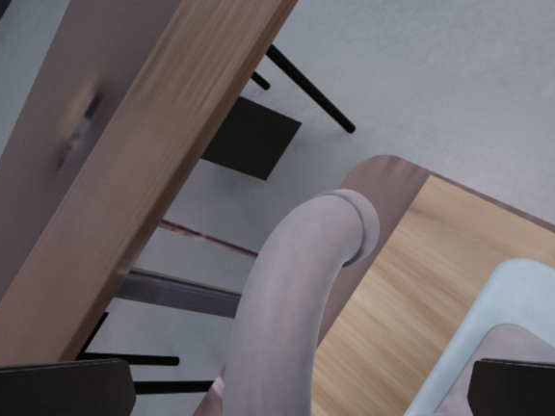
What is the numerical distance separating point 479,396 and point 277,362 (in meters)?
0.042

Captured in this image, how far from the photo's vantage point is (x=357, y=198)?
117 mm

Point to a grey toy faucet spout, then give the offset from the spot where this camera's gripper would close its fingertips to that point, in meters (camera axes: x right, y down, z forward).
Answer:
(271, 303), offset (-0.006, -0.017, -0.003)

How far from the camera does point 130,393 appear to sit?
97 mm

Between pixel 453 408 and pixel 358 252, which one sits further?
pixel 453 408

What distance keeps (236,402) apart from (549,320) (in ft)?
0.562

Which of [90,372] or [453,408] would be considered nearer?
[90,372]

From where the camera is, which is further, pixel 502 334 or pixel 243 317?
pixel 502 334

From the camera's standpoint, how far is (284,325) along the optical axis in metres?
0.090

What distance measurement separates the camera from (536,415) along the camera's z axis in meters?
0.066

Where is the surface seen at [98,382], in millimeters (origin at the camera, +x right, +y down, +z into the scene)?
(-32, 32, 83)

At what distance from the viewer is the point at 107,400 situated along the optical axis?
0.086 metres

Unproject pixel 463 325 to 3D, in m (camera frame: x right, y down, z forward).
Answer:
(0.094, 0.060, 0.216)

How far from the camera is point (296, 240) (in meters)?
0.100

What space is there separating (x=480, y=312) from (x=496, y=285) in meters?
0.016

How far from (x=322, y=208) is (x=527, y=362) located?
0.055 m

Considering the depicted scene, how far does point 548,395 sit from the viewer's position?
0.062 metres

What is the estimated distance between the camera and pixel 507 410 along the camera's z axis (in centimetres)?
7.5
